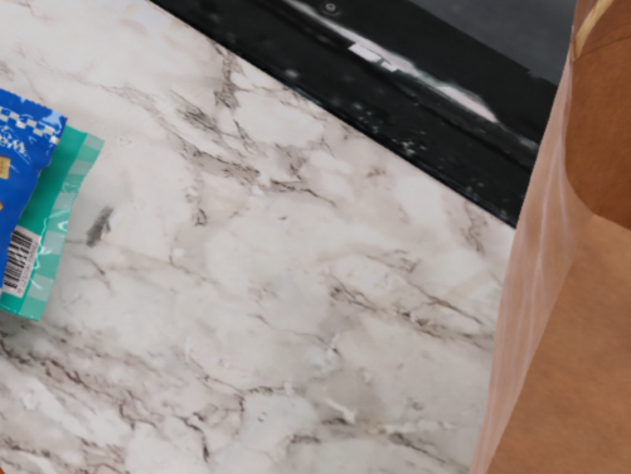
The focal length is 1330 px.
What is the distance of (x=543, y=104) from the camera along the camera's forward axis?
86.2 centimetres

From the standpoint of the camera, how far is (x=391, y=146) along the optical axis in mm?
820

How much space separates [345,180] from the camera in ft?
2.593

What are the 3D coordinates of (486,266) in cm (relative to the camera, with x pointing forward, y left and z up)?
(76.6, -9.9, -1.7)

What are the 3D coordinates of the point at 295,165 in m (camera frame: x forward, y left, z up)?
(0.791, 0.012, 0.042)

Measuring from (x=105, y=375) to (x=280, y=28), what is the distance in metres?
0.292

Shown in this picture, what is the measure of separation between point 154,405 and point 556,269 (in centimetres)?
31.0

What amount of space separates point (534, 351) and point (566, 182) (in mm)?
64

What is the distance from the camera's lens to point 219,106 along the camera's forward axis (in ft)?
2.665

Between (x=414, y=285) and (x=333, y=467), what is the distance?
0.132 metres

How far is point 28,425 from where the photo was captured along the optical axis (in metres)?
0.646

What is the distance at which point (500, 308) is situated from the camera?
535 mm

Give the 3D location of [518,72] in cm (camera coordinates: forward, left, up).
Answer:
(87.8, -13.4, 10.8)

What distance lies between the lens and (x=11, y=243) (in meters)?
0.666

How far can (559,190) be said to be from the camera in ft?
1.341

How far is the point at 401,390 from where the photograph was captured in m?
0.698
